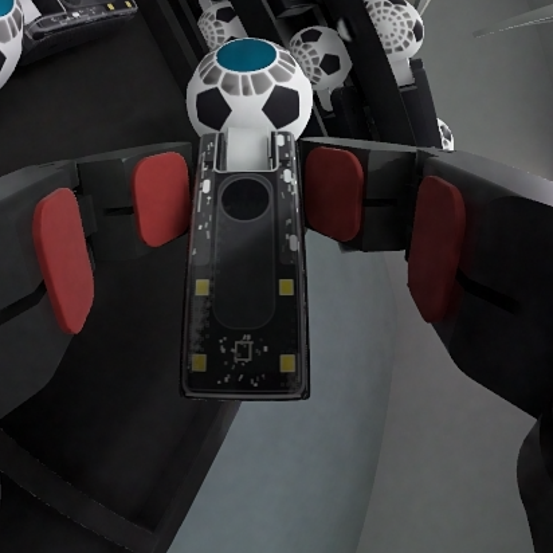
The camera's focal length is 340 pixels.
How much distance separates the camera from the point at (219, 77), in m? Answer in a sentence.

The camera sees the point at (219, 77) at a depth of 0.132 m.

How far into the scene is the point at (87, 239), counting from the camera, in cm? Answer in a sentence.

In camera coordinates, the point at (87, 239) has a depth of 11.7 cm.

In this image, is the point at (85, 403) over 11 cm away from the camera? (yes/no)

yes

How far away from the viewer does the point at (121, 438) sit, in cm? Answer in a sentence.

The camera is separated from the point at (121, 438) by 16.8 cm.

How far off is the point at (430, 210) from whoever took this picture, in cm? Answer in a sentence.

The point at (430, 210) appears at a camera distance of 7.8 cm.

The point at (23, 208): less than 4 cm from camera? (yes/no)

no

